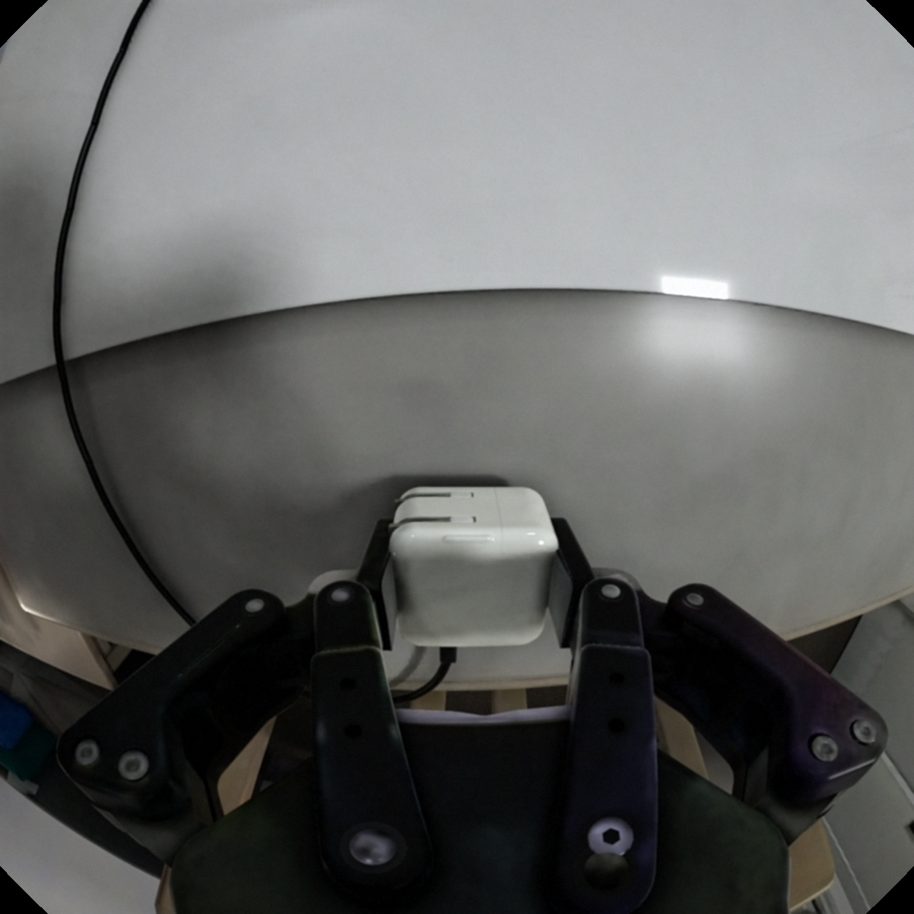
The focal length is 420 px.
1. What's the actual width across the white charger at (475, 540)?
4.2 cm
2. distance the black cable at (131, 544) and the white charger at (475, 540)
15.2 cm
3. What distance is the black cable at (131, 544) from the camera at?
14.3 cm
4. distance camera the white charger at (475, 540)
10.3 cm
